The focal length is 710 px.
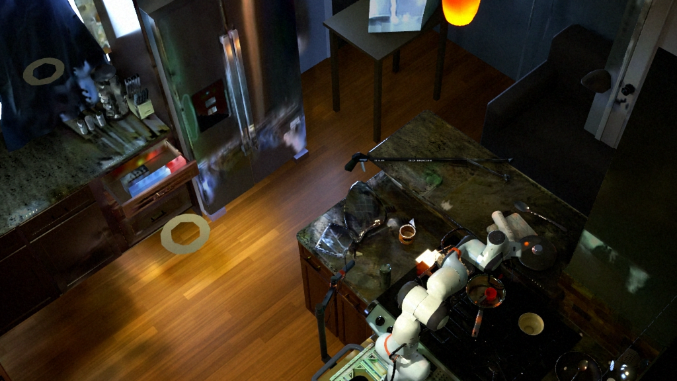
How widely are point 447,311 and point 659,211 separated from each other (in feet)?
2.765

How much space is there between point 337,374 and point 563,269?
3.809 feet

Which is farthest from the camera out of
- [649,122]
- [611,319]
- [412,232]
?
[412,232]

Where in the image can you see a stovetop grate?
[486, 340]

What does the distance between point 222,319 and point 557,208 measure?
84.48 inches

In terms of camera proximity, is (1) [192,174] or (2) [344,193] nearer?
(1) [192,174]

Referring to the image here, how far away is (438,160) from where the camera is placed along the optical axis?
376.1 centimetres

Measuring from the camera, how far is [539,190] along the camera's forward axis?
363.3 cm

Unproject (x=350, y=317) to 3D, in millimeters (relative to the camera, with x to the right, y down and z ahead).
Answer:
(62, 684, 3835)

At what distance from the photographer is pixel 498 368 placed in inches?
125.72

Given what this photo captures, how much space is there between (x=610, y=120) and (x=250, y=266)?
2495 millimetres

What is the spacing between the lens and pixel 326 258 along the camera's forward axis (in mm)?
3619

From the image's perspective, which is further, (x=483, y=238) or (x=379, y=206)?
(x=379, y=206)

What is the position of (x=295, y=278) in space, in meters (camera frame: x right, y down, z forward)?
(-0.280, 0.571, 4.619)

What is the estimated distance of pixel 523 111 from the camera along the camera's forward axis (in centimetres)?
483.4

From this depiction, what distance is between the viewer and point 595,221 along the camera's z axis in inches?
112.61

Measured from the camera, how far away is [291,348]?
169.75 inches

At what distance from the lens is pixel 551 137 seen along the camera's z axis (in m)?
4.714

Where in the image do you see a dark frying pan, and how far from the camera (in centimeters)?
(570, 365), 321.7 centimeters

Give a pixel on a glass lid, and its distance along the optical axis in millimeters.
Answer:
[539,256], 3346 millimeters
